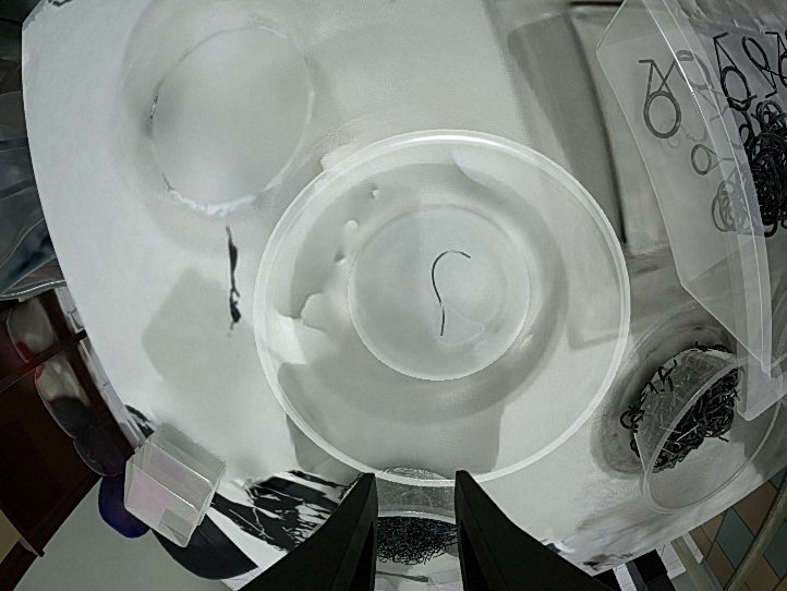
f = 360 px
[request] To aim straight at the clear bowl at pixel (x=554, y=333), how far up or down in the gripper frame should the gripper travel?
[reply] Up by 3.1 centimeters.
[request] To line the hand up with point (x=759, y=155), how far left or right, and how far up or down?
[reply] Right by 16.6 centimeters, then up by 12.0 centimeters.
[request] Is point (x=775, y=177) left or right of the robot hand?
[reply] Right.
[request] Distance, please: fingertips to point (x=750, y=164).
[reply] 20.6 centimeters.
[request] fingertips to the clear bowl at pixel (x=554, y=333), forward component along the gripper's pointing direction only?
[reply] 4.5 centimeters.
[request] Robot self-check: advance 11 centimeters in gripper direction; still short of point (x=759, y=155)?
[reply] No.
